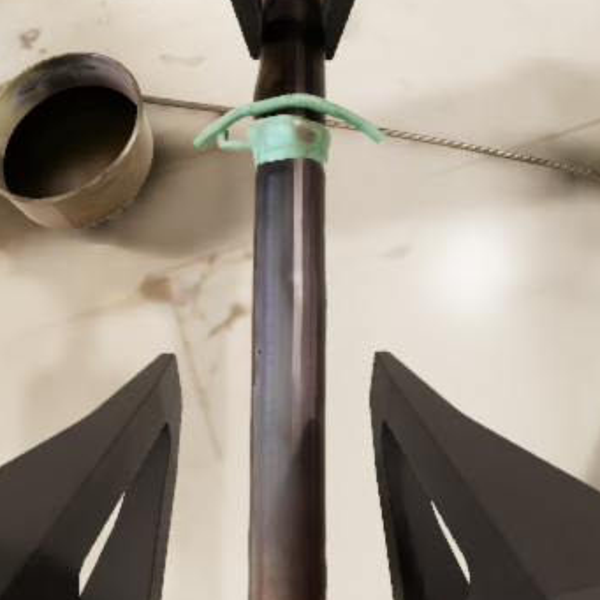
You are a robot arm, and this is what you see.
Prompt: Would the black tube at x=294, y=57 remain out ahead of the end effector after it moves 20 cm forward? Yes or no?
Response: no

Prompt: If you want to line up with the small round pot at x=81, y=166, is it a left or a right move?
Response: left

Prompt: In the wrist-mounted camera's frame, is an up or a down shift needed to point at the black tube?
Response: up

Prompt: Could you tell me how far to the left or right the black tube is from the fingers, in centimetres?
Response: right by 0.6

